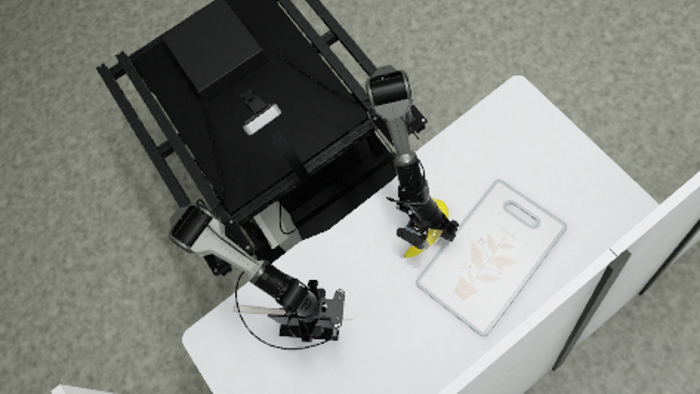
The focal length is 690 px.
The white cutting board at [481, 295] lies at roughly 175 cm from the camera.
Of the spot at [67, 276] and the spot at [601, 279], the lower depth value goes to the spot at [601, 279].
The distance from the camera to the spot at [557, 86] is 272 cm.
The spot at [130, 295] is at a depth of 279 cm.
